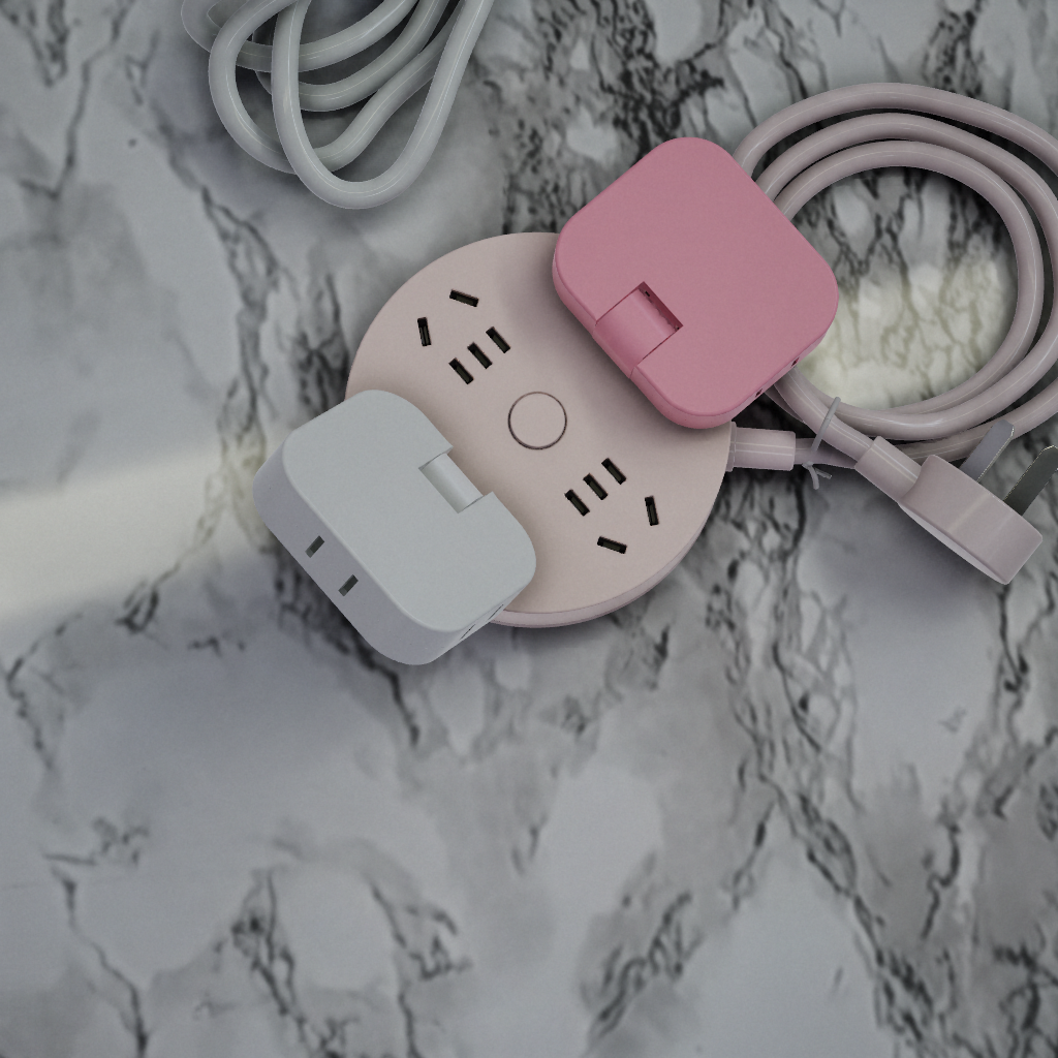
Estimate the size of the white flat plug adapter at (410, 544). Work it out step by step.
Real span ≈ 6.7 cm
Opposite edges: (305, 423), (482, 627)
Apparent span = √((482 - 305)² + (627 - 423)²) = 270 px
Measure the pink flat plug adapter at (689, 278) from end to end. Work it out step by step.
Real span ≈ 6.7 cm
Opposite edges: (608, 186), (779, 379)
Apparent span = √((779 - 608)² + (379 - 186)²) = 258 px
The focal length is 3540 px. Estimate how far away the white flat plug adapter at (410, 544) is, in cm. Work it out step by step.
Distance = focal length × real span / apparent span = 3540 × 6.7 / 270 = 87.8 cm
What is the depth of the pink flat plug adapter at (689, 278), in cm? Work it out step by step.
Distance = focal length × real span / apparent span = 3540 × 6.7 / 258 = 91.9 cm
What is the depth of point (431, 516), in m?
0.887
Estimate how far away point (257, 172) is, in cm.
95.7
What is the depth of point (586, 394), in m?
0.920
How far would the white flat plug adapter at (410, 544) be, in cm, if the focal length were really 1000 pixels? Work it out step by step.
Distance = focal length × real span / apparent span = 1000 × 6.7 / 270 = 24.8 cm
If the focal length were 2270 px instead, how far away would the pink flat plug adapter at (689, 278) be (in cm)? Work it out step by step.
Distance = focal length × real span / apparent span = 2270 × 6.7 / 258 = 58.9 cm
